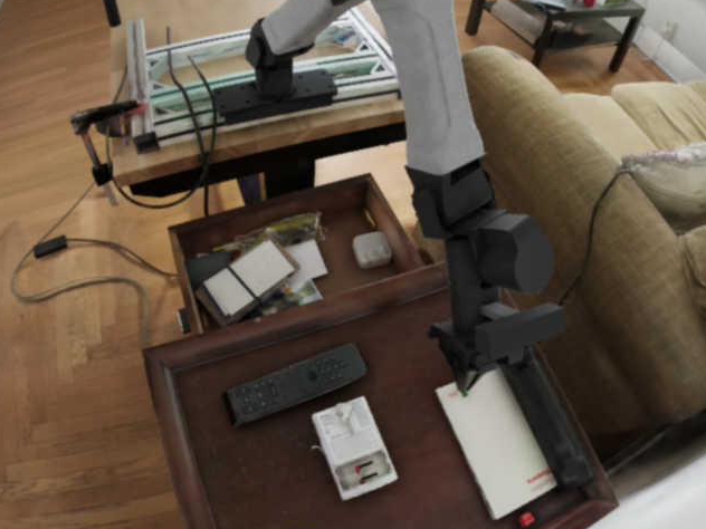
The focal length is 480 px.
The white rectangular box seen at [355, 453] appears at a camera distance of fifty-three centimetres.
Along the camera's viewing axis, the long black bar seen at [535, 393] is fifty-eight centimetres out.
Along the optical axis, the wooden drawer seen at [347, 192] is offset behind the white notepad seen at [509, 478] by thirty-one centimetres.
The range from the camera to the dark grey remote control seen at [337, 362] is sixty centimetres.
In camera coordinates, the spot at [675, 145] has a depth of one hundred thirty-two centimetres.
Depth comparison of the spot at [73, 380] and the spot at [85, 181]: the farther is the spot at [85, 181].
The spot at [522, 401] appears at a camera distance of fifty-nine centimetres.
